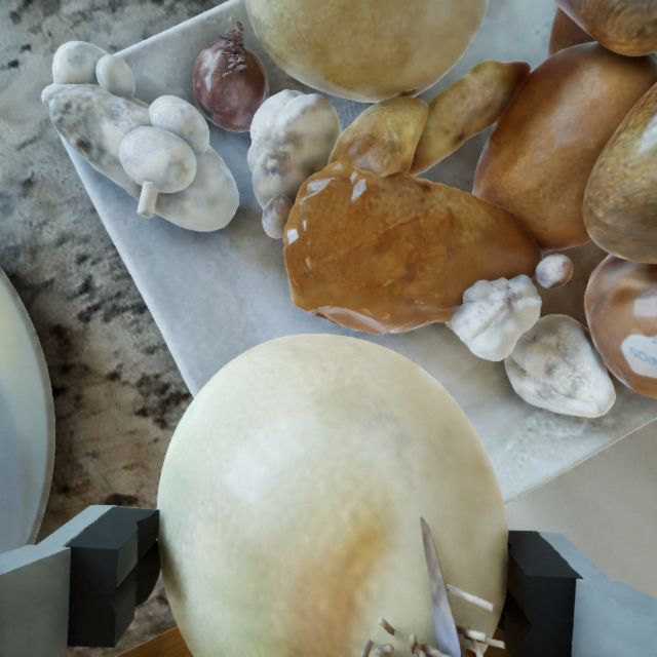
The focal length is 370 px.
The range from the camera to pixel (223,218) is seventeen centimetres.
The depth of the garlic bulb at (482,325) is fifteen centimetres.
Of pixel (363,631) and pixel (242,168), the lower depth value goes to pixel (363,631).
